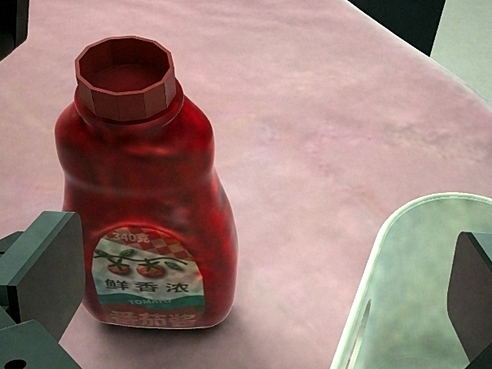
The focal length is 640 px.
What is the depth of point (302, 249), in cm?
37.4
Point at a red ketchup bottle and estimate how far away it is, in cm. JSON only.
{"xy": [139, 123], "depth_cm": 21.9}
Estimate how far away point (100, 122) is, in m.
0.219
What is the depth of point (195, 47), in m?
0.496
